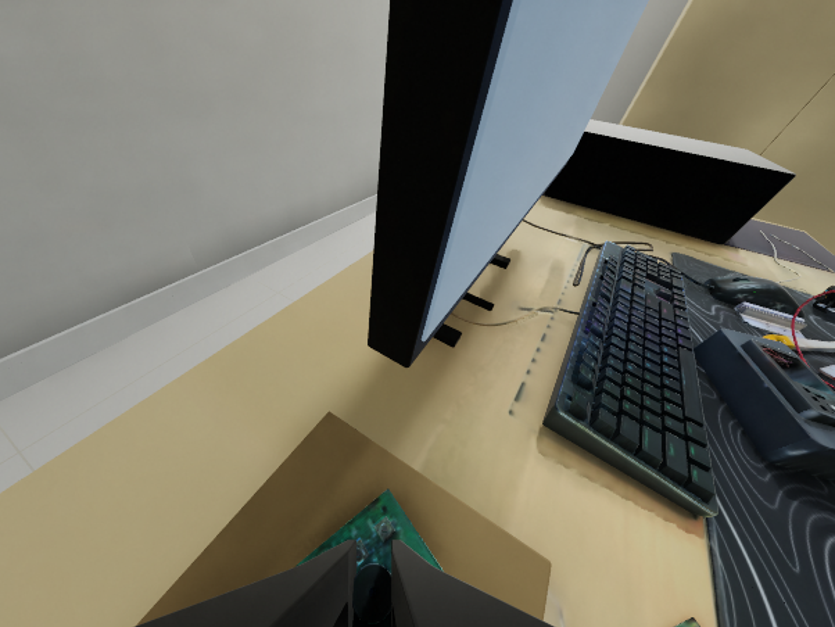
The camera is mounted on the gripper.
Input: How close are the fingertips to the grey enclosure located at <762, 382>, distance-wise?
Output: 0.431 m
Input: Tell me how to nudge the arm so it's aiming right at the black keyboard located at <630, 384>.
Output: right: 0.237 m; up: 0.043 m
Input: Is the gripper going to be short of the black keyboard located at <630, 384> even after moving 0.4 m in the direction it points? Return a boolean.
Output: false
